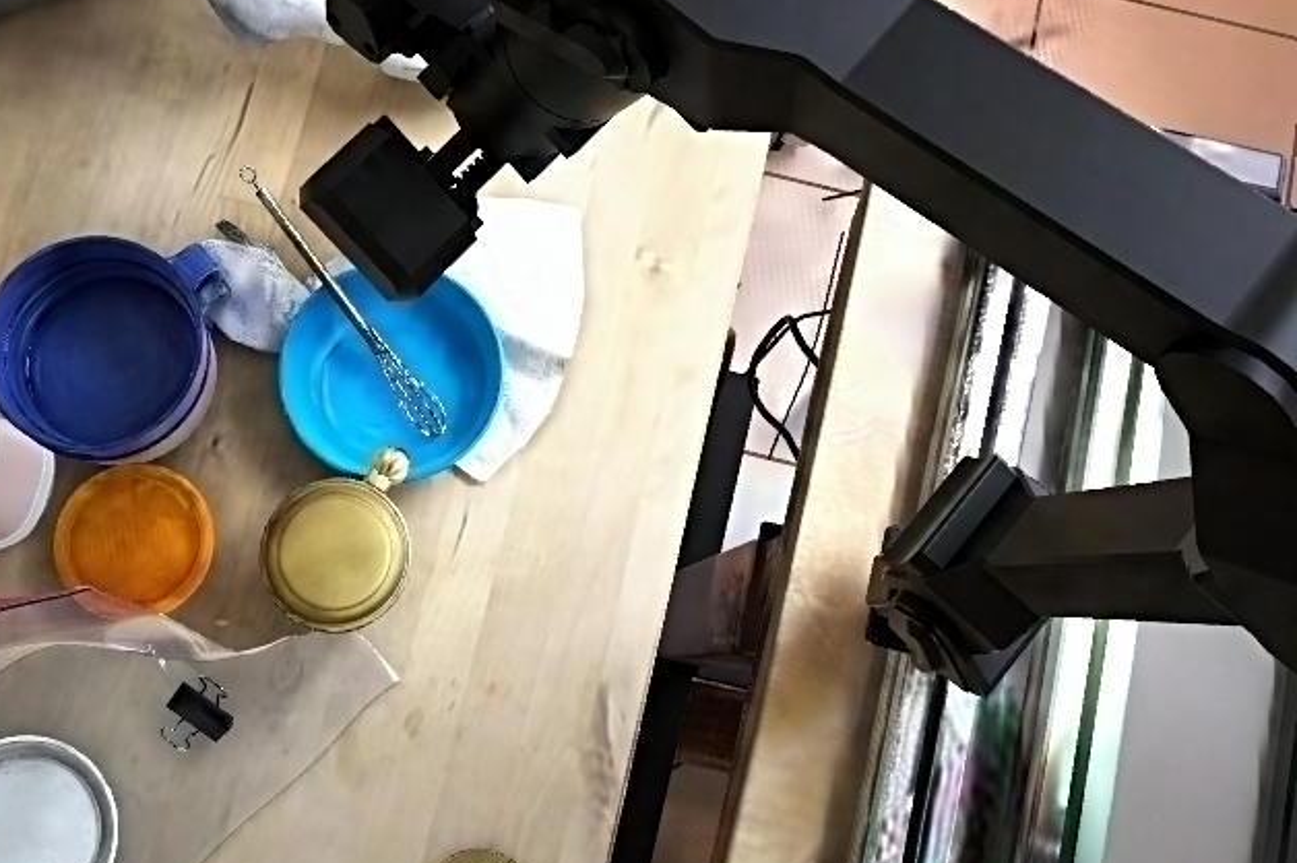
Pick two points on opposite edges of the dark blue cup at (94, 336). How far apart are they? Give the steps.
True size ≈ 10.7 cm
Endpoints: (74, 451), (113, 237)
Size in pixels = √((113 − 74)² + (451 − 237)²) = 218 px
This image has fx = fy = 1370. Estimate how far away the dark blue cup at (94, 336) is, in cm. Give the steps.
Distance from the camera = focal length × true size / size in pixels = 1370 × 10.7 / 218 = 67.2 cm
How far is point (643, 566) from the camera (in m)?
0.73
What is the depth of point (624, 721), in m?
0.71
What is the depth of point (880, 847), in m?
0.71
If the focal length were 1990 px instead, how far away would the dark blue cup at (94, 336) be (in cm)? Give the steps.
Distance from the camera = focal length × true size / size in pixels = 1990 × 10.7 / 218 = 97.7 cm
